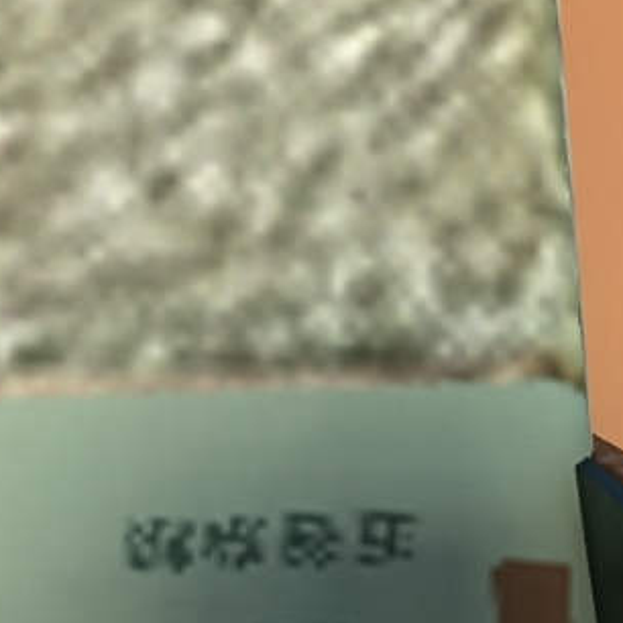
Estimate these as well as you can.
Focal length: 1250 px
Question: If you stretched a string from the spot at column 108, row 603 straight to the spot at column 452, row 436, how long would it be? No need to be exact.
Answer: 4 centimetres.

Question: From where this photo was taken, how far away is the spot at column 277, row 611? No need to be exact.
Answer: 12 centimetres.

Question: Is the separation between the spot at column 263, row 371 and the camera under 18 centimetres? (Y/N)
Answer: Y.

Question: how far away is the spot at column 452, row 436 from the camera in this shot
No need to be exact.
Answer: 13 centimetres.

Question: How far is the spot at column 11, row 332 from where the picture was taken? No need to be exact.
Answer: 13 centimetres.

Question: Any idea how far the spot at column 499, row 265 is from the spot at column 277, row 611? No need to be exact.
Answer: 4 centimetres.

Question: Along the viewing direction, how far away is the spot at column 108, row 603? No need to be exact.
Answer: 12 centimetres.

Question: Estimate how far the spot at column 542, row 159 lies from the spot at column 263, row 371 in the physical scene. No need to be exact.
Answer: 4 centimetres.

